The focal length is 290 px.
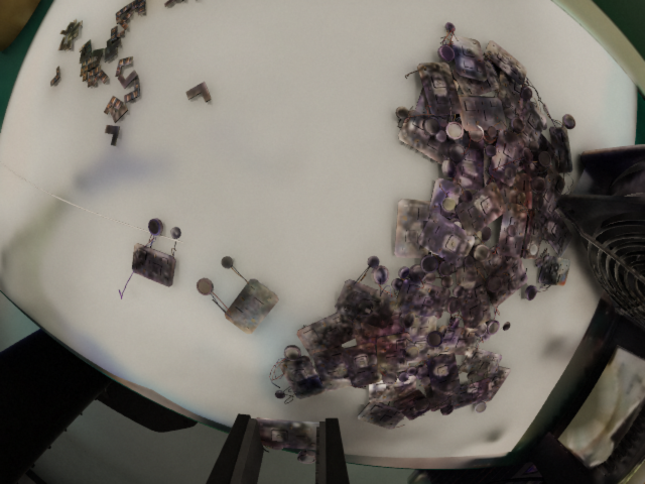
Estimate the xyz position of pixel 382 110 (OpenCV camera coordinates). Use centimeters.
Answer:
(2.5, -5.5, 11.0)

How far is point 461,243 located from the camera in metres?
0.11

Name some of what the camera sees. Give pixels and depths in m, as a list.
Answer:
- electronic component [567, 120]: 0.096 m

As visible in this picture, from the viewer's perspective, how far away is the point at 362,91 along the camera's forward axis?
108 millimetres

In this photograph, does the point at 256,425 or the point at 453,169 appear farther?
the point at 453,169

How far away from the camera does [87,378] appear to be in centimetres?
30.4

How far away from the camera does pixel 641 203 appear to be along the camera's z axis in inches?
2.35

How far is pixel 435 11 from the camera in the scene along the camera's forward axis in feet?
0.33

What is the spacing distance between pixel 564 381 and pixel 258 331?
21.9cm

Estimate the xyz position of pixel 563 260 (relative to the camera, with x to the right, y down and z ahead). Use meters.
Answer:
(0.134, 0.010, 0.118)

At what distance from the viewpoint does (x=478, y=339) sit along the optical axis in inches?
4.91

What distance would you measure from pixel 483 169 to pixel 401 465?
0.621 feet

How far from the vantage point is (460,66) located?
0.328 ft

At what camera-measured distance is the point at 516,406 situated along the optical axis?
13.8cm

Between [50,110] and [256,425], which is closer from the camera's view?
[256,425]

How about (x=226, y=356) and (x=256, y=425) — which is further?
(x=226, y=356)

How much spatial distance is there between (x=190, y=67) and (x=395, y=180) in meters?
0.11

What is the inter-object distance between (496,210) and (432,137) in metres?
0.04
